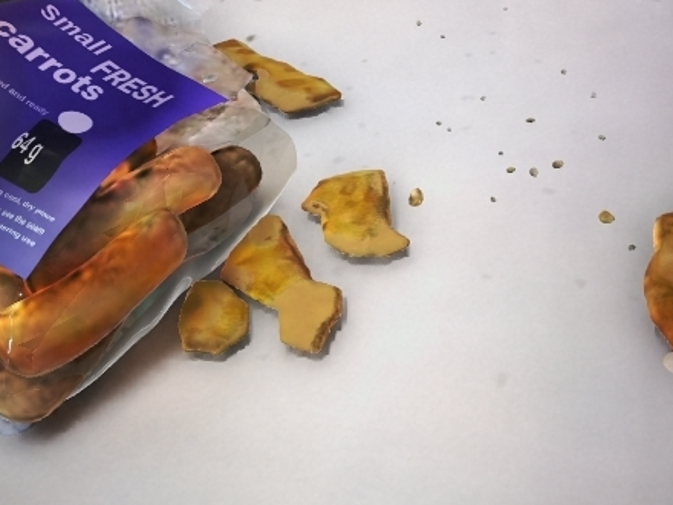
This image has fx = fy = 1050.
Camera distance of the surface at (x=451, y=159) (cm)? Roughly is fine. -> 22 cm
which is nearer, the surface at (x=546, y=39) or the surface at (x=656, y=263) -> the surface at (x=656, y=263)
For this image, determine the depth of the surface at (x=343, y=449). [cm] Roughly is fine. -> 16 cm
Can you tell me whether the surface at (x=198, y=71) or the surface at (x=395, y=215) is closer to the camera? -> the surface at (x=395, y=215)
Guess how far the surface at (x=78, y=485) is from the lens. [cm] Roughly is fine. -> 17 cm
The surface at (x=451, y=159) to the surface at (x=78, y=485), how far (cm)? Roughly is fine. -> 10 cm
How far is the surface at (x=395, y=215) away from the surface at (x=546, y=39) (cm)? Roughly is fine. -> 7 cm
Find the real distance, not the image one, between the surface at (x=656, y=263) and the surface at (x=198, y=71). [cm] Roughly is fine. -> 11 cm
